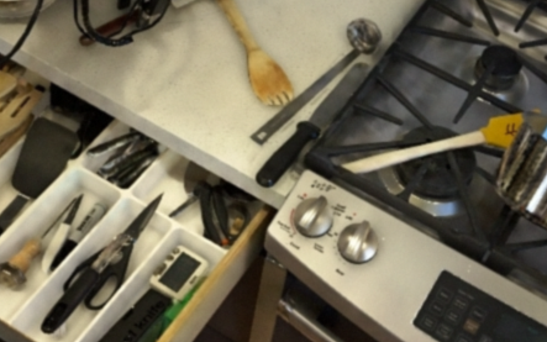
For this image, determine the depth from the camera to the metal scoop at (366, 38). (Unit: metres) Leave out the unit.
1.56
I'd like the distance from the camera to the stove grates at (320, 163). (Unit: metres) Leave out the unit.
1.36
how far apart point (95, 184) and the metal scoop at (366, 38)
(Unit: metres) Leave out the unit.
0.48
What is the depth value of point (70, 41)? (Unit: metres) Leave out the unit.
1.50
